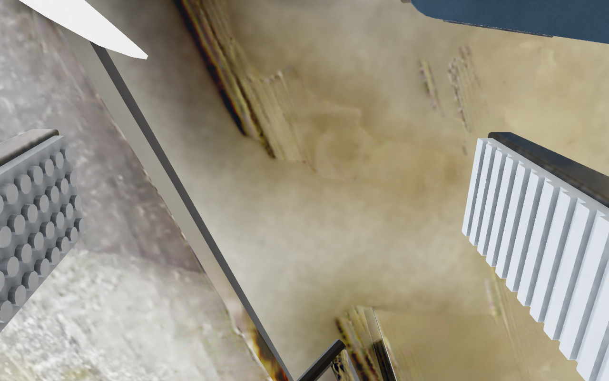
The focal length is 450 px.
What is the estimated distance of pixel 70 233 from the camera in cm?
8.7

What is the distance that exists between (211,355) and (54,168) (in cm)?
18.0

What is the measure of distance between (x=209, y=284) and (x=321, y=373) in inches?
5.44

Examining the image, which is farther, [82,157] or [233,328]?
[233,328]

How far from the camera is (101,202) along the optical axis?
7.98 inches

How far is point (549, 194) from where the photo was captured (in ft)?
0.223

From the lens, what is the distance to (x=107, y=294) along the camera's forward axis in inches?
8.68

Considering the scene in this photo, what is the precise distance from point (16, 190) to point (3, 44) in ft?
0.470

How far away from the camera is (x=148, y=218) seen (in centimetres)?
20.7

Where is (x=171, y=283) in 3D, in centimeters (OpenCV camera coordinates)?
(-6.6, 4.6, 22.0)

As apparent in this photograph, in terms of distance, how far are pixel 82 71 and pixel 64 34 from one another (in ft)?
0.050

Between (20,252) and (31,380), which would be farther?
(31,380)

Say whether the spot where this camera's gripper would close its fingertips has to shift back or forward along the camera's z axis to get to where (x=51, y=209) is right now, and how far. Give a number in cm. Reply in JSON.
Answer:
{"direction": "back", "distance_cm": 2.4}

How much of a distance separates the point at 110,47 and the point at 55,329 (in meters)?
0.147

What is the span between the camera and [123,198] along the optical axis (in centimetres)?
20.3

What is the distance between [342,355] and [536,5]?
0.867 metres

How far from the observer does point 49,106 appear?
0.186 meters

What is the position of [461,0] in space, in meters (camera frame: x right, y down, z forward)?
(0.309, -0.374, 0.881)

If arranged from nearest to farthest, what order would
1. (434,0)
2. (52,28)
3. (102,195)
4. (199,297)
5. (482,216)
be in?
(482,216) → (52,28) → (102,195) → (199,297) → (434,0)

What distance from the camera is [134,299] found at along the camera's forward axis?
0.730 feet

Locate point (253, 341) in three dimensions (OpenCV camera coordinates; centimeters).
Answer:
(-2.8, 8.2, 24.3)

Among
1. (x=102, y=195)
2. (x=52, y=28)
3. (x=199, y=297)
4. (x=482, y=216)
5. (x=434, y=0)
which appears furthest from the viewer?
(x=434, y=0)

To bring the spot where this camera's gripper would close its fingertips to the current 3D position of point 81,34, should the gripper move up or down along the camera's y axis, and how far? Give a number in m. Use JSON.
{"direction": "up", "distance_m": 0.052}

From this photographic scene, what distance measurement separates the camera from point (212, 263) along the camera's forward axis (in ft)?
0.760

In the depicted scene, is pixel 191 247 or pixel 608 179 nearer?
pixel 608 179

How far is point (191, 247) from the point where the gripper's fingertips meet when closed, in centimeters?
12.3

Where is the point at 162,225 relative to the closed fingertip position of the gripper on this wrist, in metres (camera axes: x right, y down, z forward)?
(-0.060, 0.022, 0.103)
